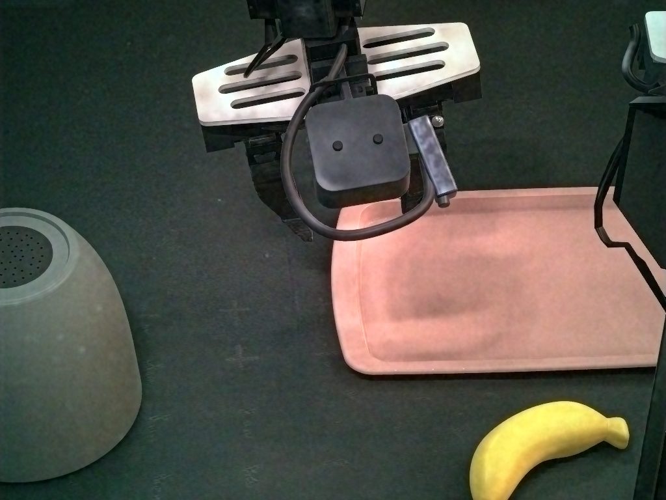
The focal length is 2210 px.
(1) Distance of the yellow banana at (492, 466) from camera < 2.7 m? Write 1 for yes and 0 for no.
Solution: 1
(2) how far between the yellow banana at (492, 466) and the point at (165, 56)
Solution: 0.43 m.
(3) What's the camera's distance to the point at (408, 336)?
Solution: 1.25 m.
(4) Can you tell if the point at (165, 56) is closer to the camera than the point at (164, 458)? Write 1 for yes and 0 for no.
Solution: 0
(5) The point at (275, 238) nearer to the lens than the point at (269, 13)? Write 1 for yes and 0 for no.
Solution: 0
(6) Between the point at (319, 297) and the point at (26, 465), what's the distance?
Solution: 0.21 m.
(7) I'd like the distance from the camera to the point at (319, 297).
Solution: 1.28 m.
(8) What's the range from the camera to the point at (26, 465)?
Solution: 1.17 m.
